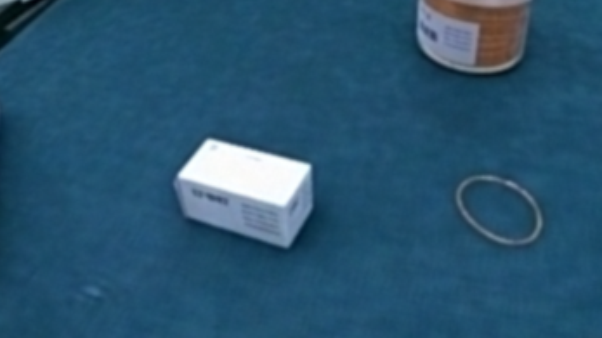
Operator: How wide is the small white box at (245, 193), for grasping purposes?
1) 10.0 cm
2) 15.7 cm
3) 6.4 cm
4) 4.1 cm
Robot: 4)
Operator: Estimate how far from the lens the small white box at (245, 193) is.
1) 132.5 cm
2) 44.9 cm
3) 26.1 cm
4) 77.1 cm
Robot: 3)
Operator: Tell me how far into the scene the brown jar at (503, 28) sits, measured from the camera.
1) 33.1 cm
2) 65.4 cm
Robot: 1)
